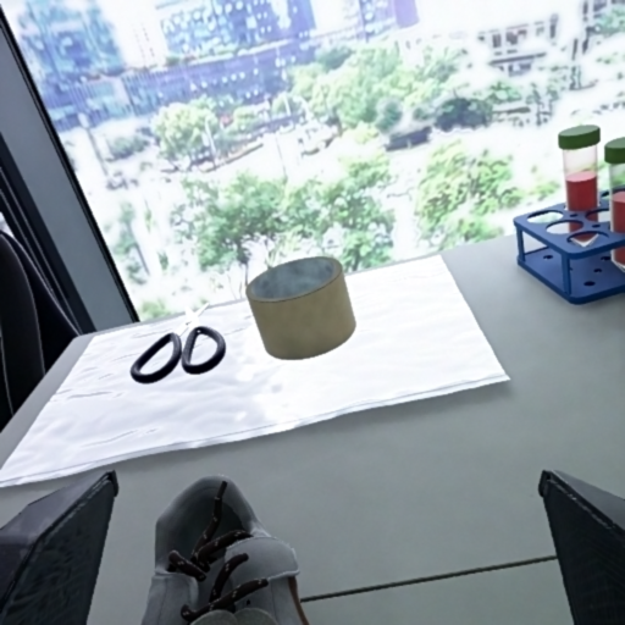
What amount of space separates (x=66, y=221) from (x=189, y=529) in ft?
2.857

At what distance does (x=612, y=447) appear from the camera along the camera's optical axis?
321mm

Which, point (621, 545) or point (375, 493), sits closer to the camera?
point (621, 545)

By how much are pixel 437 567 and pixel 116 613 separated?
0.567 feet

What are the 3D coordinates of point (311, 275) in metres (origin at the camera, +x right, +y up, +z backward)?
(-0.001, 0.035, -0.536)

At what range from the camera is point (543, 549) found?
275 millimetres

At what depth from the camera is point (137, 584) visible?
0.321 m

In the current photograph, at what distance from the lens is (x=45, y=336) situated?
0.850 m

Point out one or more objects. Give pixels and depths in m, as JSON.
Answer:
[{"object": "blue tube rack", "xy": [559, 275], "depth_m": 0.498}, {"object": "beige tape roll", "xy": [293, 299], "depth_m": 0.459}, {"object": "plastic bag", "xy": [243, 396], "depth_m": 0.463}, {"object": "black scissors", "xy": [183, 327], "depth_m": 0.603}]

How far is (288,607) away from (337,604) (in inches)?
2.18

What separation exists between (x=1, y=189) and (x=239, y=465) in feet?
2.514

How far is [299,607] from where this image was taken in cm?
23.6

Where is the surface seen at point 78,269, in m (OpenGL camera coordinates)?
(-0.422, 0.078, -1.030)

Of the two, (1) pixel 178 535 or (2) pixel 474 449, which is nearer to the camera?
(1) pixel 178 535

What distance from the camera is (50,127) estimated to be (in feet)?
3.422

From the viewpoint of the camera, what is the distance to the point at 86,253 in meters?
1.070

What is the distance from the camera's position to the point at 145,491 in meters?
0.391

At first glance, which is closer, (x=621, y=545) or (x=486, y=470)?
(x=621, y=545)
